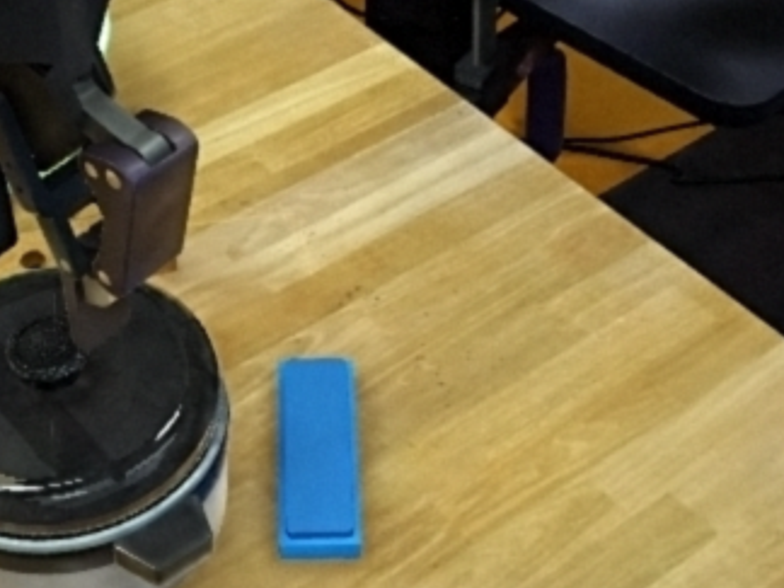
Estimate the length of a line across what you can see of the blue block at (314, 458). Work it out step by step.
Real size: about 3.2 cm
Edge pixels: (278, 458), (358, 458)
Size in pixels = 358 - 278 = 80 px
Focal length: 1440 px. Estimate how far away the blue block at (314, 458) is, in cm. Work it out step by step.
Depth = focal length * real size / size in pixels = 1440 * 3.2 / 80 = 57.6 cm
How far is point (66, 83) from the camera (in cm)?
40.3
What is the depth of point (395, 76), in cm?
77.2
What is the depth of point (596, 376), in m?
0.624
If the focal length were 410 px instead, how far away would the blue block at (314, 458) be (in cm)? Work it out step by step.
Depth = focal length * real size / size in pixels = 410 * 3.2 / 80 = 16.4 cm
